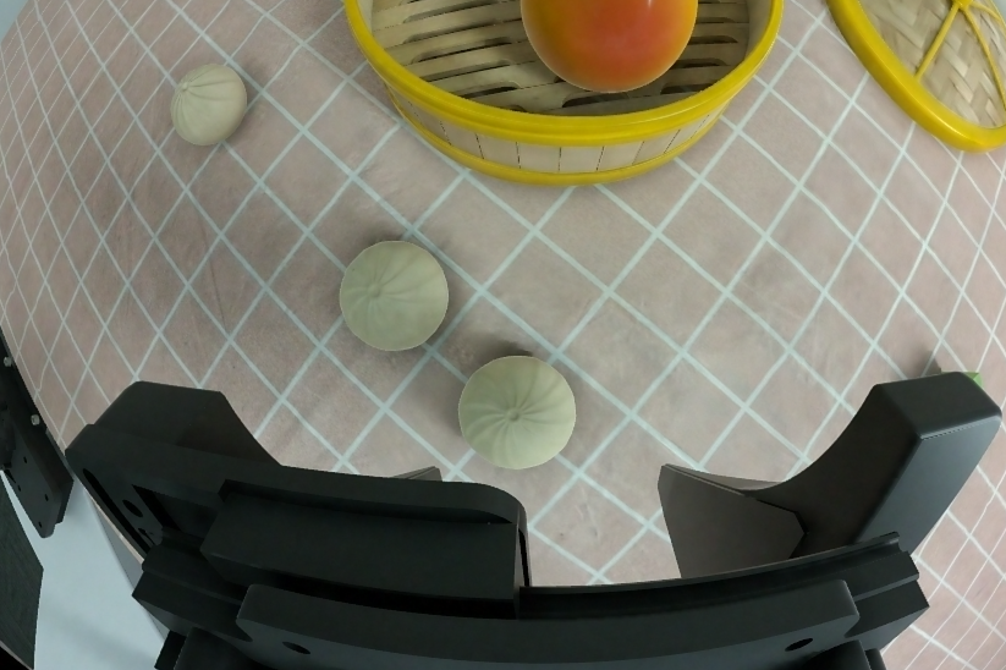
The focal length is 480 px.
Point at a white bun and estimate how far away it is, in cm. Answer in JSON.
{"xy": [532, 410], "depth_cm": 19.2}
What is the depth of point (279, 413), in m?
0.23
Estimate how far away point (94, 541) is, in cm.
23.1
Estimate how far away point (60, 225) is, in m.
0.24
